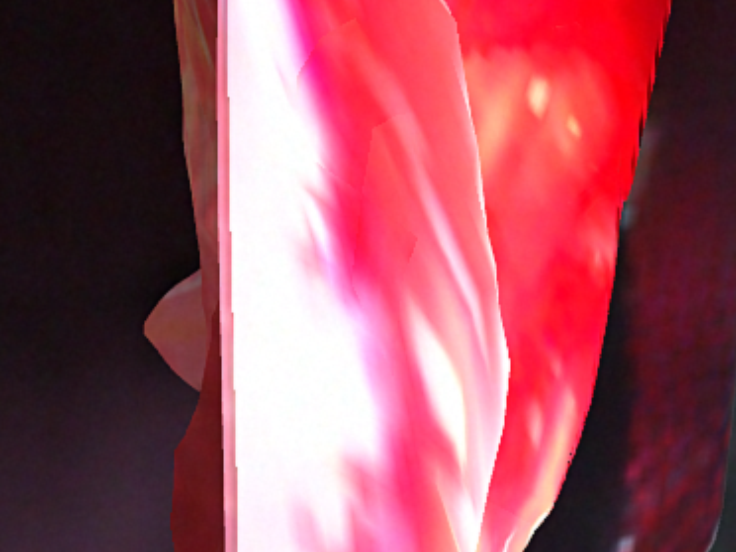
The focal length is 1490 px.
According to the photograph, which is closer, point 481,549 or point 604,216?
point 481,549

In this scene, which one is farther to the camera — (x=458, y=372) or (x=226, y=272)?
(x=458, y=372)

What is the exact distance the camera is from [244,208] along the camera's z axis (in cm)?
7.7

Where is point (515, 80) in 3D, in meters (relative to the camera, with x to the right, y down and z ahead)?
(0.028, -0.037, 0.284)

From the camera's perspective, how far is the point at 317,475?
77 mm

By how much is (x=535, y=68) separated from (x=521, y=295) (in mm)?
44

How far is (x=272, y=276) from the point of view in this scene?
0.258 ft

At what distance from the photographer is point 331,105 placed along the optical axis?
9.2 cm

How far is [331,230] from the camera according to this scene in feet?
0.284

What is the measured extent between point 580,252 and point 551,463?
0.041 m

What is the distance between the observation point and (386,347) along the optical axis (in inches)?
3.48

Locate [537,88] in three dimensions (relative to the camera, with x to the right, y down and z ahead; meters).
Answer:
(0.033, -0.036, 0.288)

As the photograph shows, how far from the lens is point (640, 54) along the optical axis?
306 millimetres

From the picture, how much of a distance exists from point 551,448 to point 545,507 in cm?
1.3

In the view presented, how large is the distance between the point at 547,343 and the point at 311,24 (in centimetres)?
19.8

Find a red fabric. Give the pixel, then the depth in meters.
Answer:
(372,446), 0.083 meters

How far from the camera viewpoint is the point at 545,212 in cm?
28.6

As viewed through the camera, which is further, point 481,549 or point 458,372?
point 481,549
